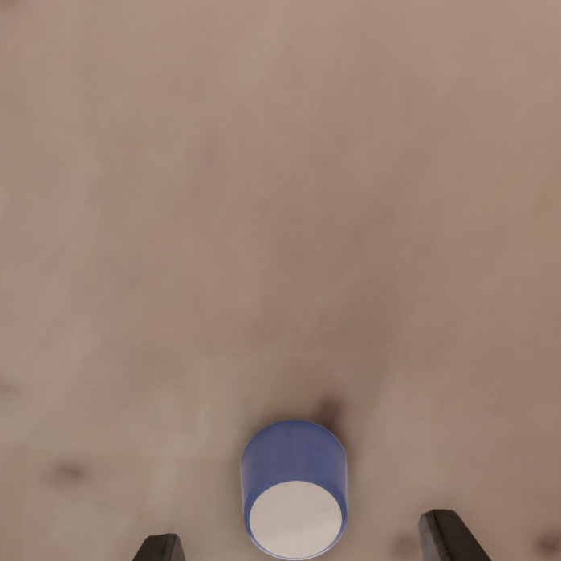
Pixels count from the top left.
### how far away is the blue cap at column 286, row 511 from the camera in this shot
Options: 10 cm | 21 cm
10 cm

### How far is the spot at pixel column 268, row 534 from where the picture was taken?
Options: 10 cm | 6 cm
10 cm

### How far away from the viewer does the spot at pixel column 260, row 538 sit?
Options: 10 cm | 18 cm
10 cm

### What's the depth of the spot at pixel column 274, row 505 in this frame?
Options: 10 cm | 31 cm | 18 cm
10 cm

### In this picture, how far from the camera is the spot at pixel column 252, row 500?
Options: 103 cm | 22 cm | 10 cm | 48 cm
10 cm

